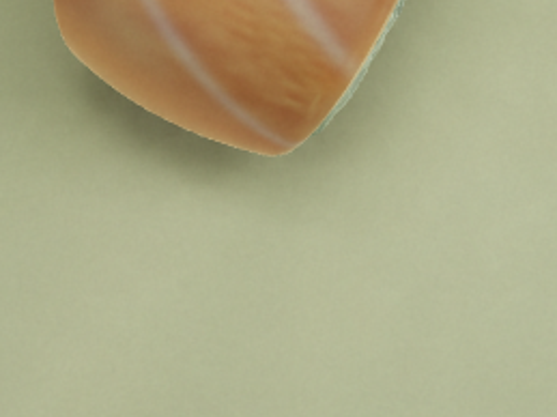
If I'm looking through this camera, how far away is the spot at pixel 506,170, in cm?
10.1 cm

Does the spot at pixel 162,267 sit beyond the 20 cm mark from the camera?
No

Find the depth of the spot at pixel 69,396. (in cm)
9.4 cm

